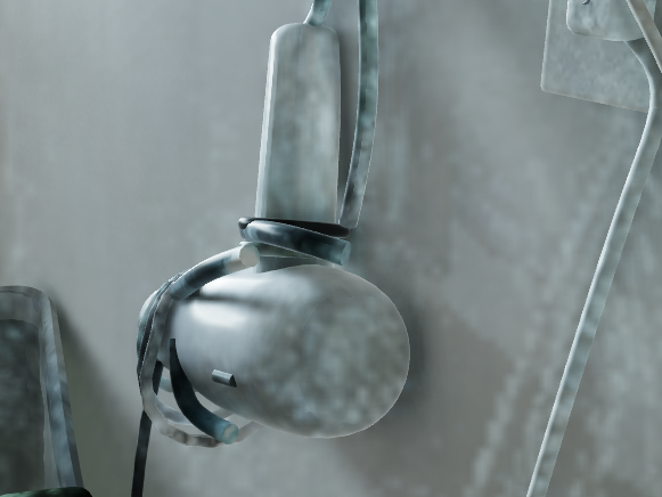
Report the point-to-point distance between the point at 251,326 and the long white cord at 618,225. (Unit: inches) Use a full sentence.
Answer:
distance from the point at 251,326 to the long white cord at 618,225 is roughly 6.9 inches
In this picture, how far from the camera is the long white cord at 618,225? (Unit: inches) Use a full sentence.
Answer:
In this image, the depth of the long white cord at 618,225 is roughly 11.4 inches.
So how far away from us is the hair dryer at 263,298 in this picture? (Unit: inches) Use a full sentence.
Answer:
In camera coordinates, the hair dryer at 263,298 has a depth of 16.4 inches.
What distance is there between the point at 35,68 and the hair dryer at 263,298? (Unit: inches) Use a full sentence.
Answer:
The vector from the point at 35,68 to the hair dryer at 263,298 has a length of 19.7 inches.
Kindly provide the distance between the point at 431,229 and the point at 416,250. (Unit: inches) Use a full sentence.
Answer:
Measured point to point, the point at 431,229 and the point at 416,250 are 0.6 inches apart.
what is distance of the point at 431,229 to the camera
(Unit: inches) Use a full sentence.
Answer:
Along the camera's viewing axis, the point at 431,229 is 16.1 inches out.
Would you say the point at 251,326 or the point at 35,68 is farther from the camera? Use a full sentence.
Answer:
Comparing the point at 35,68 and the point at 251,326, the more distant object is the point at 35,68.
